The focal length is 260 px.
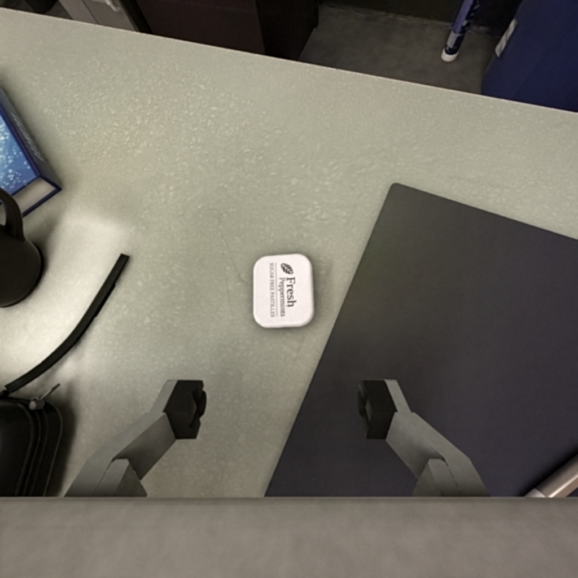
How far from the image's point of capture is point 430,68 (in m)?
1.150

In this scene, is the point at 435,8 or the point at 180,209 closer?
the point at 180,209

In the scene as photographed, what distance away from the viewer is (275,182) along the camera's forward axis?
0.253 m

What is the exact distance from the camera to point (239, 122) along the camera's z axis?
0.275 metres

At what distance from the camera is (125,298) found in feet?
0.794

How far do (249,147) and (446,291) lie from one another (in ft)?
0.757

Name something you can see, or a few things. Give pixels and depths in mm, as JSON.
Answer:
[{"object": "black zippered case", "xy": [35, 433], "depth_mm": 186}, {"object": "small white box", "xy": [285, 290], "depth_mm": 209}]

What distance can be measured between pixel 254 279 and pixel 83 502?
0.537 ft

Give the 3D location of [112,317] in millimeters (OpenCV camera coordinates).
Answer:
(-163, 26, 239)

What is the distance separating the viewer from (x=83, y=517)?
0.062 m

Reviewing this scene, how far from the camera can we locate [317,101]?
270 mm

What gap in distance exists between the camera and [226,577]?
0.176 feet

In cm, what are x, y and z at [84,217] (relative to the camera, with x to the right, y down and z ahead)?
(-21.3, -7.5, 26.9)

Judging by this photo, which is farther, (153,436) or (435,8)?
(435,8)

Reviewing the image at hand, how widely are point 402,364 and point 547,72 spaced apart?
1.241 metres

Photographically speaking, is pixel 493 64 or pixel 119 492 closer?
pixel 119 492

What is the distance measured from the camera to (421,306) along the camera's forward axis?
0.207 meters

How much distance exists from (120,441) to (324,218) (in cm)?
21.1
